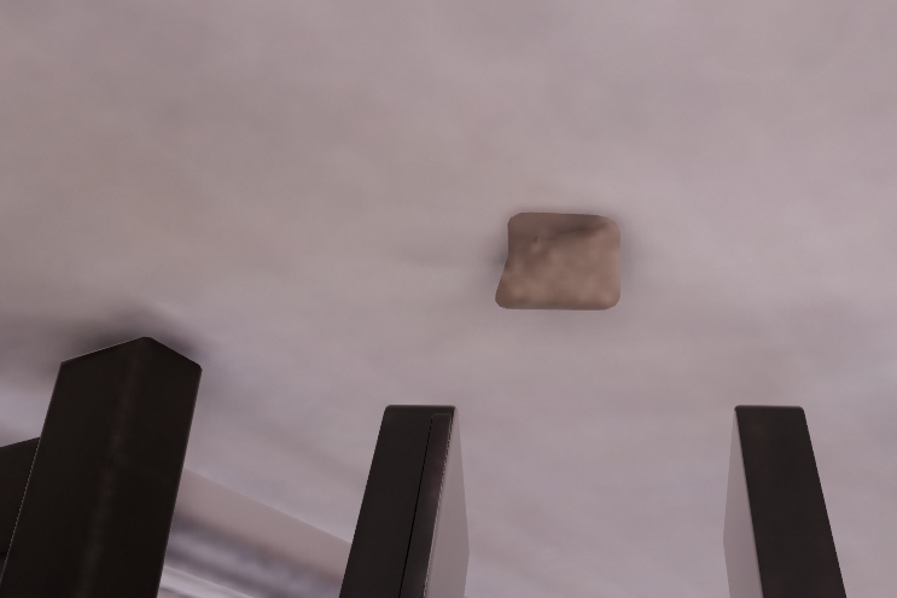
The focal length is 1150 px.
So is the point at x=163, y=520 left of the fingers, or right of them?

To line up with the point at x=163, y=520, the gripper must shift left.

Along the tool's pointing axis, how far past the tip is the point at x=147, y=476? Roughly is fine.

Ignoring sideways offset, the point at x=147, y=476 is ahead of the fingertips along the tool axis by 2 cm.

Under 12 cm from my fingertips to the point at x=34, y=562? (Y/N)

Y.

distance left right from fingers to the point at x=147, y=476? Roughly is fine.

The TCP must translate sideways to align with the point at x=147, y=476, by 6 cm left.

